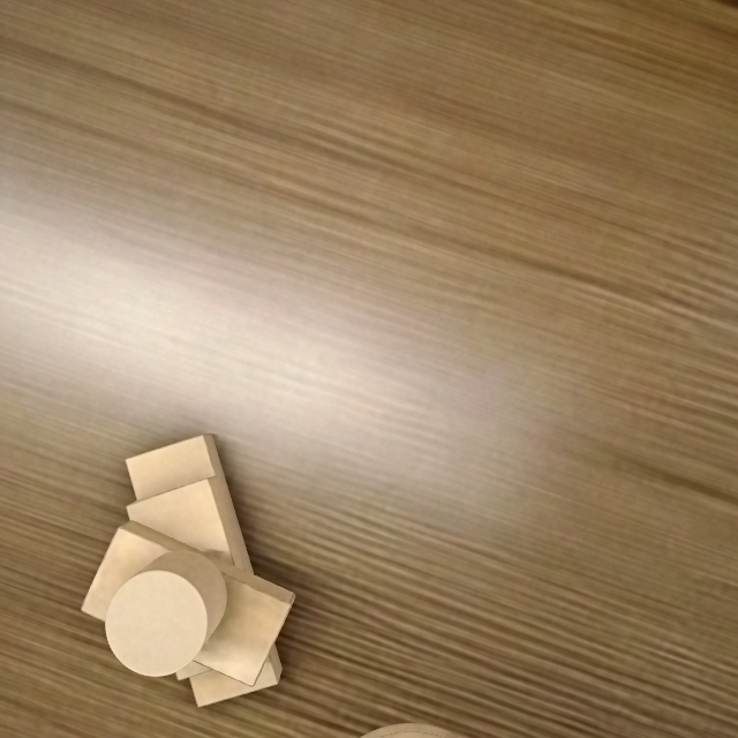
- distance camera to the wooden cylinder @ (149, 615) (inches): 9.2
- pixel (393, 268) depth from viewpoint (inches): 12.3
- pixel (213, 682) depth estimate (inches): 11.6
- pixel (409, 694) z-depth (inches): 12.1
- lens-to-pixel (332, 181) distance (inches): 12.4
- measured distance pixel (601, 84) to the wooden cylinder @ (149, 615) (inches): 9.6
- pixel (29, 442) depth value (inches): 12.3
